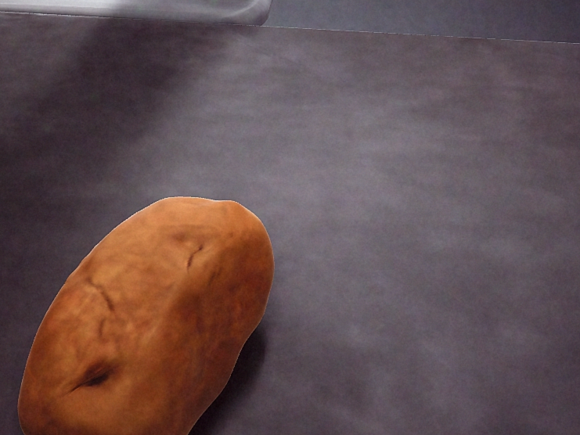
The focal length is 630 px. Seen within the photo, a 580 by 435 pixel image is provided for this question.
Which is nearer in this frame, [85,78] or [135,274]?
[135,274]

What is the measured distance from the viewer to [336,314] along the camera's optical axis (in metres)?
0.23

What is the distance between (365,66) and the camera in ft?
1.20

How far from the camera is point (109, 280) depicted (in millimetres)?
178

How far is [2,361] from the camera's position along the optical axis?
0.22 metres

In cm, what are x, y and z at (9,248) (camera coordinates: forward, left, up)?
(25.7, 11.5, -1.3)

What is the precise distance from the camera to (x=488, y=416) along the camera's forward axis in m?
0.20

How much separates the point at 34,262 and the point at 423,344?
0.15m

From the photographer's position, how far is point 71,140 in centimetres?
31.1

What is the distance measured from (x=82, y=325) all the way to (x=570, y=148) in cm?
24.7

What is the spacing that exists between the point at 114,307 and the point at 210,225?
39 millimetres

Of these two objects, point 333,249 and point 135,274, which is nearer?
point 135,274

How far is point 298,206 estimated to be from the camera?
277 millimetres

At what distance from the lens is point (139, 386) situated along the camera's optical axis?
16.4 centimetres

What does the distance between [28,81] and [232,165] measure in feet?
0.46

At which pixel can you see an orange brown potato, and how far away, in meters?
[102,381], 0.164 meters

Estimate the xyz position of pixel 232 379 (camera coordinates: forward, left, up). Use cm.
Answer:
(21.3, 1.9, -5.5)

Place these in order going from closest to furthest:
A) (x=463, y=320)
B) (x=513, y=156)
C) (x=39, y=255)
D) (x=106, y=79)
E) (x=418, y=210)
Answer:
(x=463, y=320) → (x=39, y=255) → (x=418, y=210) → (x=513, y=156) → (x=106, y=79)
